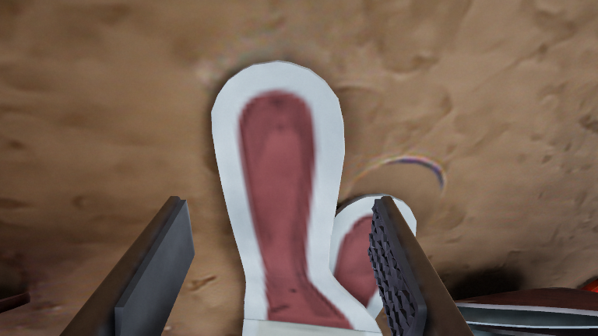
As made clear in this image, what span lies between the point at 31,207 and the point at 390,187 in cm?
17.2

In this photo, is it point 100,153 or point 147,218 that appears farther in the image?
point 147,218

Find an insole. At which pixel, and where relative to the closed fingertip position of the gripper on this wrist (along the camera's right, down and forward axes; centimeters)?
(258, 148), offset (-1.0, -3.0, 1.9)

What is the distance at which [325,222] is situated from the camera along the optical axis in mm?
155

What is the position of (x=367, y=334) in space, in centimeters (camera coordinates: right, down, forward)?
(4.1, 9.8, 20.3)

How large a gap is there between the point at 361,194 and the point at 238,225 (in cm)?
6.9

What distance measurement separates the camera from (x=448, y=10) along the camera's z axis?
144mm

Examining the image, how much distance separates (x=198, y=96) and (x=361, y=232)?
0.372 feet

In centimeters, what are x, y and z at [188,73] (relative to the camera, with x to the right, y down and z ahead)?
(-4.3, -3.7, 13.5)

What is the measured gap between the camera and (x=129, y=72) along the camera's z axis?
0.130 meters

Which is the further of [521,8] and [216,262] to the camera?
[216,262]

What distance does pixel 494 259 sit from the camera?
250mm

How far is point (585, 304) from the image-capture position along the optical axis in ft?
0.603

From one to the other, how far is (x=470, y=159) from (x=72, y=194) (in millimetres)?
200

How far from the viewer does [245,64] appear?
0.453 feet

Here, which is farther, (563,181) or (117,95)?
(563,181)

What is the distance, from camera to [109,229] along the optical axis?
0.545 ft

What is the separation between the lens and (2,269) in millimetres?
166
